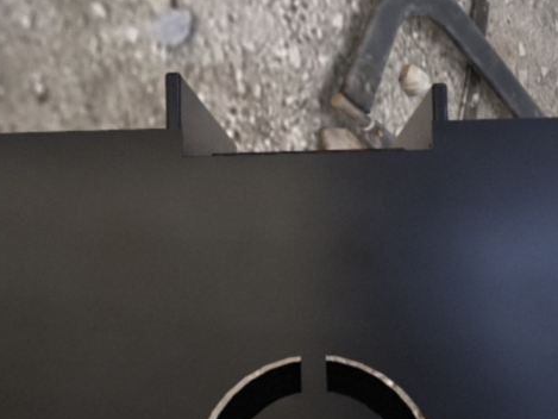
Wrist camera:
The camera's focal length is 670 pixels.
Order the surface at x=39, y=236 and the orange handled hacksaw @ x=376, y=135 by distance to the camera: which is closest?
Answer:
The surface at x=39, y=236.
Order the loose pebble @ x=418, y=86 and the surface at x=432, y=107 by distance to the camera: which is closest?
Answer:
The surface at x=432, y=107.
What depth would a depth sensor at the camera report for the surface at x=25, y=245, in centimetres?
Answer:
6.2 cm.
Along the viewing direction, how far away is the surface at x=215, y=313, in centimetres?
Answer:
6.0 cm.
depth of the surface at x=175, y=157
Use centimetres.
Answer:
6.1 cm.
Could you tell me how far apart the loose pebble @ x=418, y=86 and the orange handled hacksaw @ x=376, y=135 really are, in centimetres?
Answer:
5.4 cm.
